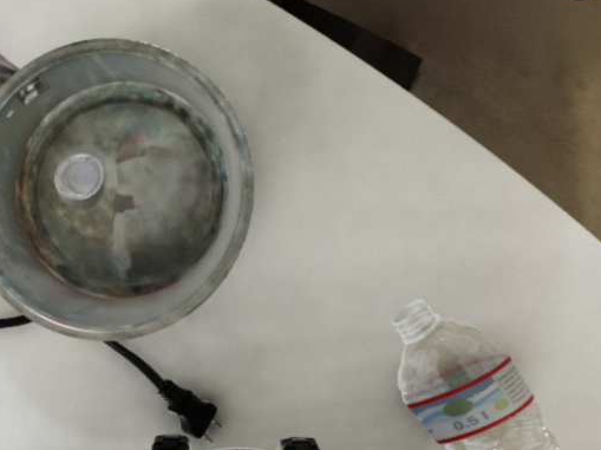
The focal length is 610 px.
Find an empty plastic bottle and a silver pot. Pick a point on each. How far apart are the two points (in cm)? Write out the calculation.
Empty plastic bottle: pixel (515, 442), depth ≈ 38.5 cm
Silver pot: pixel (72, 263), depth ≈ 36.8 cm
Gap across the image ≈ 31.3 cm
Depth gap = 38.5 − 36.8 = 1.7 cm
Straight-line distance = √(gap across the image² + depth gap²) = √(31.3² + 1.7²) = 31.3 cm
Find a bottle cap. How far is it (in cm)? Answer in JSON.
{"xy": [72, 169], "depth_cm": 35.6}
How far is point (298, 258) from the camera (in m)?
0.391
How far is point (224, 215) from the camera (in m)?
0.370
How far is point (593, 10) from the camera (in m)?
1.140
